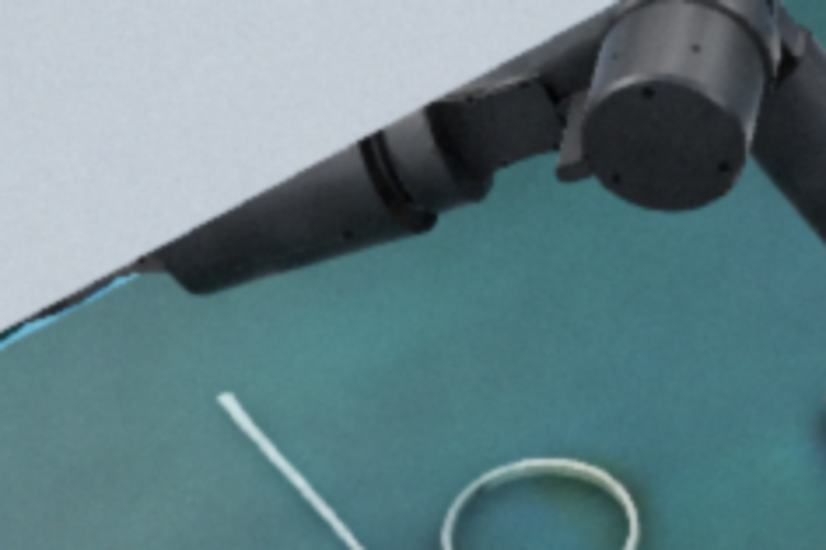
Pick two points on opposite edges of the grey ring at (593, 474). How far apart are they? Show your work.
Physical size ≈ 8.5 cm
Edges: (441, 534), (639, 534)
Size in pixels = 639 - 441 = 198 px
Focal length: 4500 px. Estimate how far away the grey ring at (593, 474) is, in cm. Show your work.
Depth = focal length * physical size / size in pixels = 4500 * 8.5 / 198 = 193.2 cm
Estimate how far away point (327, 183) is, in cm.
164.8
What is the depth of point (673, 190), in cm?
159.4
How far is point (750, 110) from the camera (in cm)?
158.6
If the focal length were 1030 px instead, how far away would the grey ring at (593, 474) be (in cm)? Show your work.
Depth = focal length * physical size / size in pixels = 1030 * 8.5 / 198 = 44.2 cm
